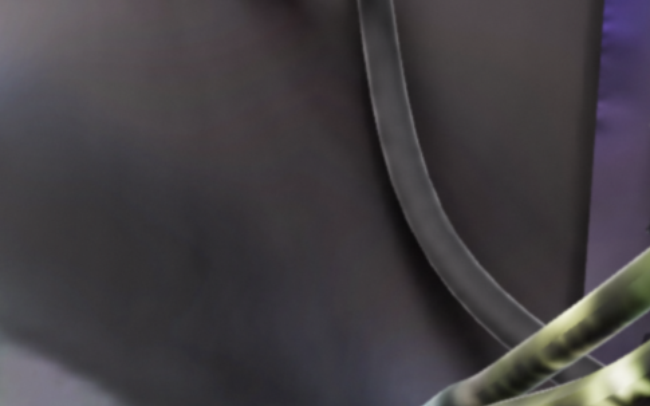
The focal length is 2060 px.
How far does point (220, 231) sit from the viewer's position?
37.5 cm

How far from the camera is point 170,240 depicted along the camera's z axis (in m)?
0.374

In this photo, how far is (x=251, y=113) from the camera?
1.297 ft

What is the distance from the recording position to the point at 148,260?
371 mm

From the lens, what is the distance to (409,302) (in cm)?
36.1

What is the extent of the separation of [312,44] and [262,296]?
2.57 inches

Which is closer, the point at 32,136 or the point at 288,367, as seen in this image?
the point at 288,367

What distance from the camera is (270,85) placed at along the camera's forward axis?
1.313 feet

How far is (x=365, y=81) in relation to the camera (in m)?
0.400

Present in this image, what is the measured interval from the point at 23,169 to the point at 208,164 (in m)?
0.035

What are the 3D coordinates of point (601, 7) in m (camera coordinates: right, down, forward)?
(0.055, -0.039, 0.410)

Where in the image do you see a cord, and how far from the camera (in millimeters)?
(471,292), 343 millimeters

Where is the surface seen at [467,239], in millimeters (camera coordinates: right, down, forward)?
(25, 6, 370)

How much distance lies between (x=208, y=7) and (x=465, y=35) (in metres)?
0.053

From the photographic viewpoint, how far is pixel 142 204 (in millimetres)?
381

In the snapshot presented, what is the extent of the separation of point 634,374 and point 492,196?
15.3 centimetres
